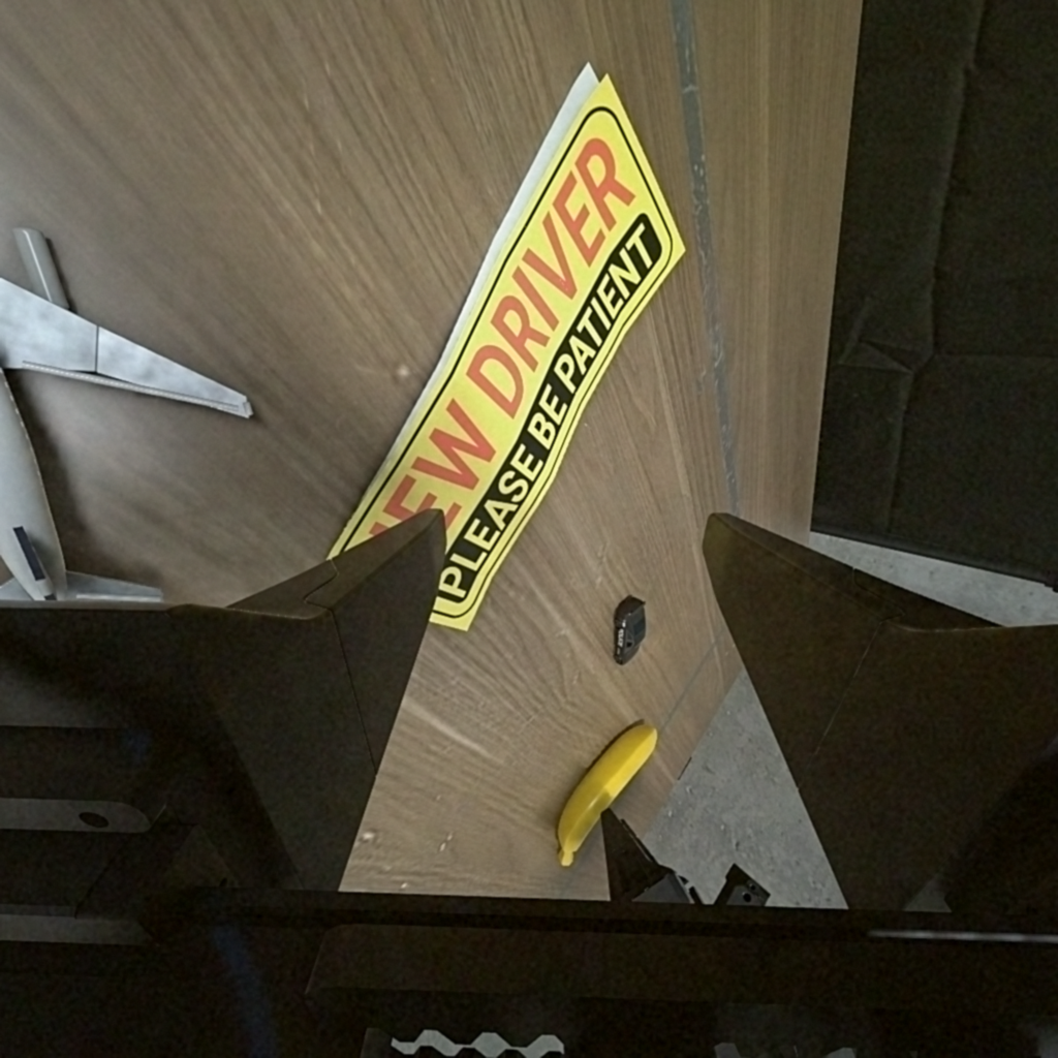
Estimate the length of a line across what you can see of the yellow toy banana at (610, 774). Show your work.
Real size ≈ 15.0 cm
Endpoints: (561, 842), (647, 725)
Size in the image = √((647 − 561)² + (842 − 725)²) = 145 px
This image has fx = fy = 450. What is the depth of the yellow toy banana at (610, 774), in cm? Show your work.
Distance from the camera = focal length × real size ÷ size in the image = 450 × 15.0 ÷ 145 = 46.6 cm
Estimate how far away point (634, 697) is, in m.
0.507
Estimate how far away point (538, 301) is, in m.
0.229
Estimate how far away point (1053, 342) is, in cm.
46.2
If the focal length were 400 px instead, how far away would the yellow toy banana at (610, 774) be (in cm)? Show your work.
Distance from the camera = focal length × real size ÷ size in the image = 400 × 15.0 ÷ 145 = 41.4 cm
